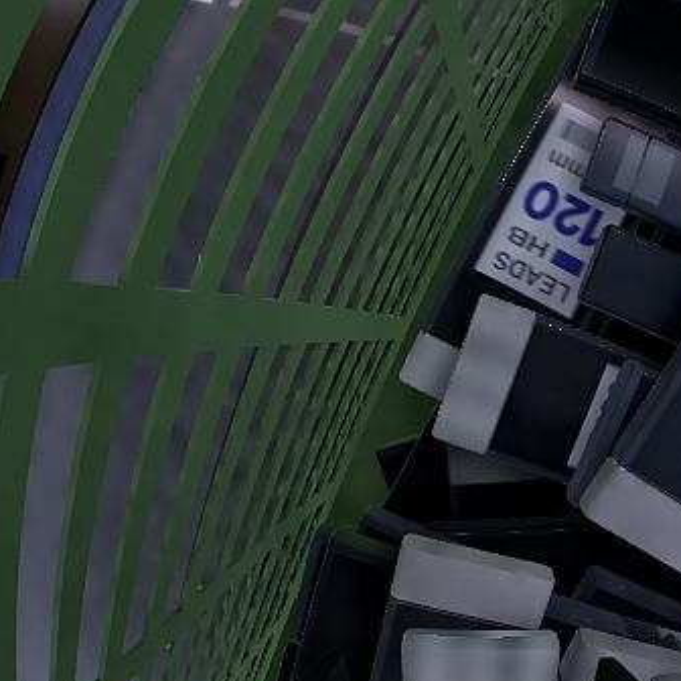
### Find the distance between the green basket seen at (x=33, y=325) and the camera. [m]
The green basket seen at (x=33, y=325) is at a depth of 0.039 m.

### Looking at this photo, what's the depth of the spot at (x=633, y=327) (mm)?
From where the picture was taken, the spot at (x=633, y=327) is about 115 mm away.

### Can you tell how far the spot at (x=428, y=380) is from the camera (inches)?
The spot at (x=428, y=380) appears at a camera distance of 4.9 in.

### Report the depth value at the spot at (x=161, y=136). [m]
Along the camera's viewing axis, the spot at (x=161, y=136) is 0.182 m out.

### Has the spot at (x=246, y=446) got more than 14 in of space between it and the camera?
nope

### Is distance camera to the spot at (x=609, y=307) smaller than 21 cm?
yep

